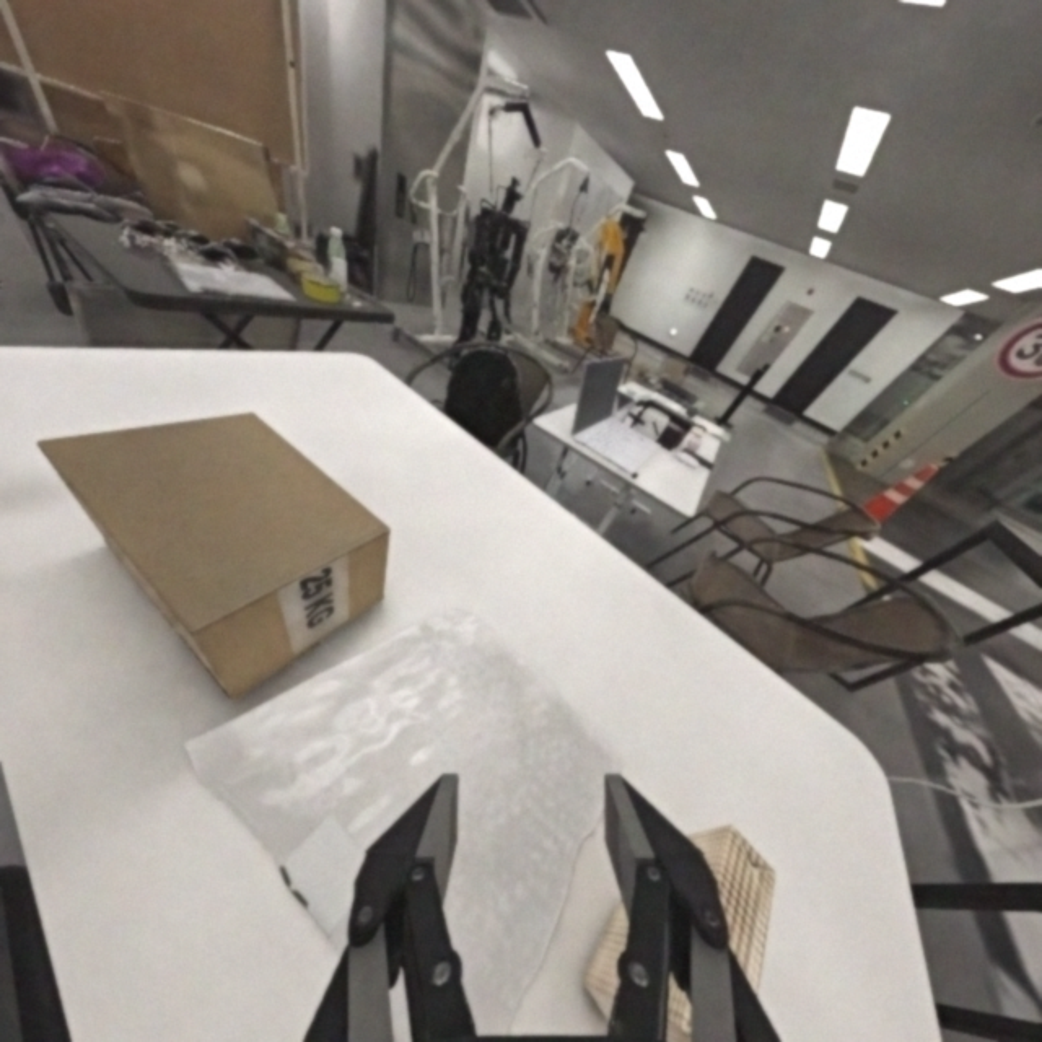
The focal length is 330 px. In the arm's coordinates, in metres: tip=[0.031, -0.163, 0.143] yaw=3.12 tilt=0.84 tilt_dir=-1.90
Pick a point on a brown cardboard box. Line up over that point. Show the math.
Brown cardboard box: at (285, 582)
Spot straight below the gripper: (456, 839)
Offset right in the image ≈ -0.159 m
Offset up in the image ≈ 0.116 m
Image right, in the arm's axes = (cos(yaw), sin(yaw)) = (cos(3.12), sin(3.12)) = (-1.000, 0.022)
Image up, in the arm's axes = (-sin(yaw), cos(yaw)) = (-0.022, -1.000)
Move = offset right × image right + offset up × image up = -0.159 × (-1.000, 0.022) + 0.116 × (-0.022, -1.000) = (0.156, -0.119) m
New position = tip + move = (0.031, -0.163) + (0.156, -0.119) = (0.187, -0.282) m
Distance to move = √(0.156² + (-0.119)²) = 0.196 m
Lined up to begin with (within 0.02 m)? 0.196 ≥ 0.02, so no
